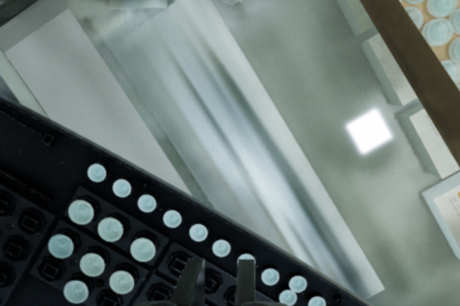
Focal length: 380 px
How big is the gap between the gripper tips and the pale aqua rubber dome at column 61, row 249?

10.4 centimeters

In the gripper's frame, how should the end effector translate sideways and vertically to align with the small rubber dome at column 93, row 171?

left by 7.3 centimeters / up by 3.6 centimeters

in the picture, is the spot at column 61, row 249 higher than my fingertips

yes

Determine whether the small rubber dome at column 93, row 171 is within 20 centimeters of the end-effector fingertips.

yes

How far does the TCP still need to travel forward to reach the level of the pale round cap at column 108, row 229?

4.8 centimeters

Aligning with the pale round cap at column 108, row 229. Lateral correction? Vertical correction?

left by 6.6 centimeters / up by 0.5 centimeters

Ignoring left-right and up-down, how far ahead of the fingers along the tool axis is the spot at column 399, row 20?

2.9 centimeters

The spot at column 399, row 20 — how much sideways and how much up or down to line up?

right by 7.7 centimeters / up by 10.9 centimeters

